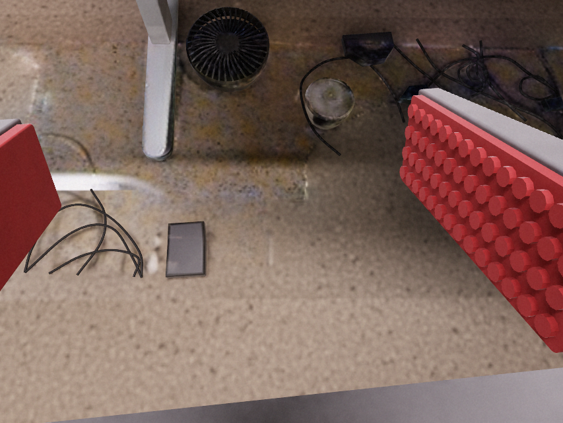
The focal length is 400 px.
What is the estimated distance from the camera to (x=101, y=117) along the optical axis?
984mm

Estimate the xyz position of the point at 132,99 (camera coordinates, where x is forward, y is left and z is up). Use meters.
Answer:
(1.004, 0.385, 0.289)

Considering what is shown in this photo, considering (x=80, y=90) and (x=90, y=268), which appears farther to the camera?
(x=80, y=90)

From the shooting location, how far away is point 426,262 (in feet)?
3.04

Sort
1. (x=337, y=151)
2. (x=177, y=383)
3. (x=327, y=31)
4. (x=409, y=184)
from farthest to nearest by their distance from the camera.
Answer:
(x=327, y=31), (x=337, y=151), (x=177, y=383), (x=409, y=184)

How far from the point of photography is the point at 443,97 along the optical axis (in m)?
0.09

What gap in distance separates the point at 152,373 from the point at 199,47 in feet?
2.56

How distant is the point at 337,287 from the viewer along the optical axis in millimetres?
897

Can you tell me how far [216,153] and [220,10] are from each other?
36.4 cm

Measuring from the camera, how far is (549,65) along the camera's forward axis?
3.623ft

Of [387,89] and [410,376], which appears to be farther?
[387,89]

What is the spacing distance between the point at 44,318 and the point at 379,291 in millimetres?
741

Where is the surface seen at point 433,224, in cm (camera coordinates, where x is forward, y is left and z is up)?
(95.4, -35.9, -3.0)

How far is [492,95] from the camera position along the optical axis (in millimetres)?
1067

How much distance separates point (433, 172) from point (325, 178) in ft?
2.93

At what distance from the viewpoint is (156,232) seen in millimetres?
908

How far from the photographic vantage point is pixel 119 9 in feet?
3.55

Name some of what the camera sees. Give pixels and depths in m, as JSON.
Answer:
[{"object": "fan", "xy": [231, 54], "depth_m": 0.963}, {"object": "tub", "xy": [338, 97], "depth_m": 0.960}]
